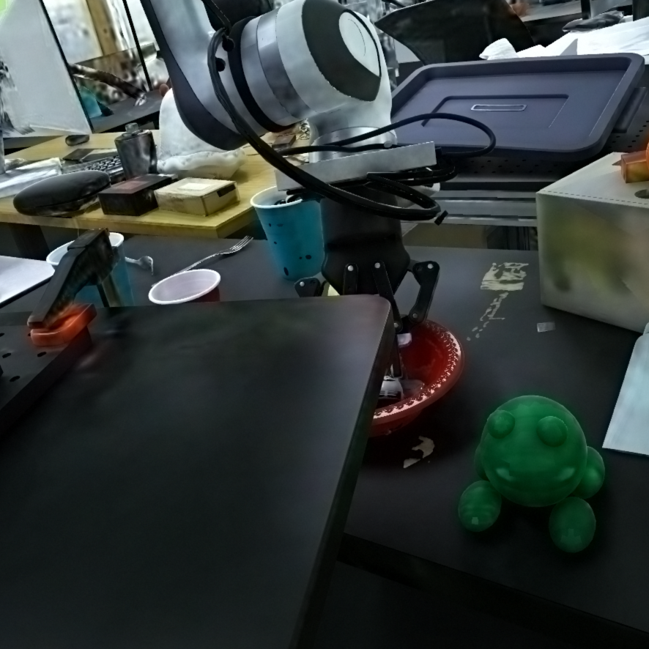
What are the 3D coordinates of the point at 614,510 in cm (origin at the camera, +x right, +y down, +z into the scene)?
(19.4, 12.4, 44.6)

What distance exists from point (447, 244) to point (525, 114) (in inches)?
18.01

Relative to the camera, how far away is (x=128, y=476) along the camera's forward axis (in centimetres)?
28.5

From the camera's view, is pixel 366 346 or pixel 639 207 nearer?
pixel 366 346

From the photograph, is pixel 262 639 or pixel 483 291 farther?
pixel 483 291

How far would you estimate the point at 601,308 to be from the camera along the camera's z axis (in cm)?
64.3

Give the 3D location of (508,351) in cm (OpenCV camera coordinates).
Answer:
(17.8, 2.6, 63.6)

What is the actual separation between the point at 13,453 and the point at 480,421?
0.37 meters

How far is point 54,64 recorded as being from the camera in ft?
4.94

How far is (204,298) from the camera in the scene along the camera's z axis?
0.66 m

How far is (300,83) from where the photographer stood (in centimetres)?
53.1

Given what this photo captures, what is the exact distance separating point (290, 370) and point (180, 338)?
8.9 cm

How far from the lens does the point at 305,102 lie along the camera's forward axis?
548mm

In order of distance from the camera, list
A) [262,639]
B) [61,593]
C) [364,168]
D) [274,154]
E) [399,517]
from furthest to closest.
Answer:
[364,168] → [399,517] → [274,154] → [61,593] → [262,639]

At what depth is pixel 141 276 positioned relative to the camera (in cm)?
101.1

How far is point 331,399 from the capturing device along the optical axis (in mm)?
310

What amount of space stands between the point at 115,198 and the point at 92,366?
967 mm
